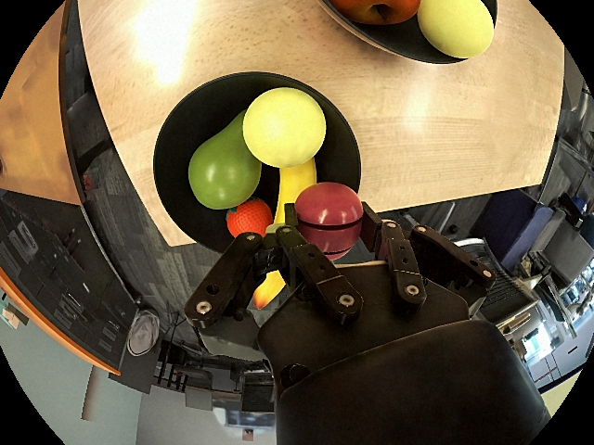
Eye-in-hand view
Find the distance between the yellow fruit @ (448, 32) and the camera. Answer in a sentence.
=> From the lens, the yellow fruit @ (448, 32) is about 8.0 cm away.
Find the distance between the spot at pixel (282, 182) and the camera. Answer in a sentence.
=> From the lens, the spot at pixel (282, 182) is about 19.0 cm away.
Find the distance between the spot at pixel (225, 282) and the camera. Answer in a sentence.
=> From the lens, the spot at pixel (225, 282) is about 8.0 cm away.
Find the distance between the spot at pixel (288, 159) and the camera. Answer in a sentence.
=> From the lens, the spot at pixel (288, 159) is about 14.0 cm away.
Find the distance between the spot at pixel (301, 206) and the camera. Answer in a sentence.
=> From the lens, the spot at pixel (301, 206) is about 13.9 cm away.
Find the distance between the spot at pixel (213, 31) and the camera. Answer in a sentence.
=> From the lens, the spot at pixel (213, 31) is about 13.4 cm away.
